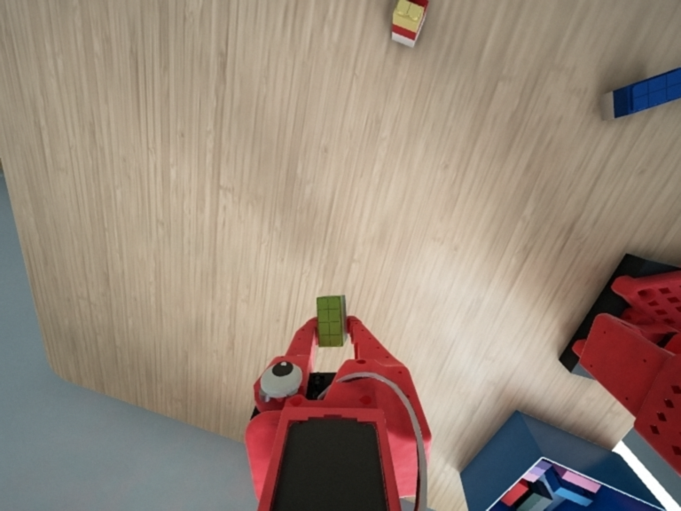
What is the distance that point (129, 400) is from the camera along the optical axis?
33.6 centimetres

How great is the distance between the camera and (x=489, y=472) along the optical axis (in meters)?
0.236

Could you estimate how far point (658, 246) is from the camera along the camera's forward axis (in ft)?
0.585

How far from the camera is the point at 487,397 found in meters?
0.240

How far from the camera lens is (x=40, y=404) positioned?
1.037 feet

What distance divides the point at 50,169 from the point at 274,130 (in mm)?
238

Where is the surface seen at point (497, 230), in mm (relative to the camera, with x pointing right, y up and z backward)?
(121, 19, -193)

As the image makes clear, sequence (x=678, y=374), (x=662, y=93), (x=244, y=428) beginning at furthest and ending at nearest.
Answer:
(x=244, y=428) > (x=662, y=93) > (x=678, y=374)

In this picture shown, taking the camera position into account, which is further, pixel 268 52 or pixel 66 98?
pixel 66 98

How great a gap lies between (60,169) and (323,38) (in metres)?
0.278

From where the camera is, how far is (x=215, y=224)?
0.234m

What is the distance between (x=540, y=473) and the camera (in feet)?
0.765

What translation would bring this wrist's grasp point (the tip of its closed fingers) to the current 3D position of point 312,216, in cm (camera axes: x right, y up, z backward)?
(-1.5, 8.1, -3.2)

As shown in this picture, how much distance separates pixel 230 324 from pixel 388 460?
0.244 meters

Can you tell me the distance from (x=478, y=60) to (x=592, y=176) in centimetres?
11.1

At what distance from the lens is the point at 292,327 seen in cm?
25.4

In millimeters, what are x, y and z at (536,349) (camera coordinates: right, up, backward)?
(169, -81, -217)

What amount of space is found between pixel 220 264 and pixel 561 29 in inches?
12.09

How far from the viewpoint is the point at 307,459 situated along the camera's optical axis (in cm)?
6.1

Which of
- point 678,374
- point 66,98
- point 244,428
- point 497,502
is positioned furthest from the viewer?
point 244,428

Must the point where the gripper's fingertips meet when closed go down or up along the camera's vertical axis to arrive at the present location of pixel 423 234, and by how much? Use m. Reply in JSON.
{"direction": "up", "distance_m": 0.064}

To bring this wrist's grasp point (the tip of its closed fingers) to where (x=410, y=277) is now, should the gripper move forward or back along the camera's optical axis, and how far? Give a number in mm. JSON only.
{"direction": "forward", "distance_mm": 33}

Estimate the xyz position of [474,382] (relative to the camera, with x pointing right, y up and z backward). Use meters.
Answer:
(0.127, -0.120, -0.237)

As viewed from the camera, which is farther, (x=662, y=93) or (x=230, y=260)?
(x=230, y=260)

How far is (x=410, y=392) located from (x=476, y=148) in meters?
0.168

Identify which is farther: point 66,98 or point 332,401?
point 66,98

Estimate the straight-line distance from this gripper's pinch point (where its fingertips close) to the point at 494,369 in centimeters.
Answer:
16.7
